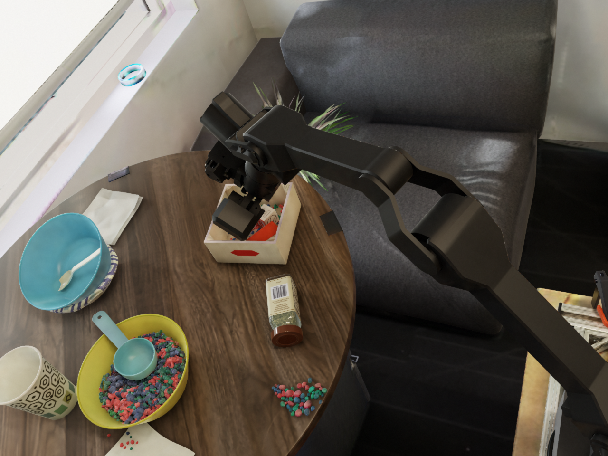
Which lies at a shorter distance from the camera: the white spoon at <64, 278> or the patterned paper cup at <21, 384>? The patterned paper cup.
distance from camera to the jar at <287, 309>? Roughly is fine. 79 centimeters.
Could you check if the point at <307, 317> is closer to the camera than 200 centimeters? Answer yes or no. Yes.
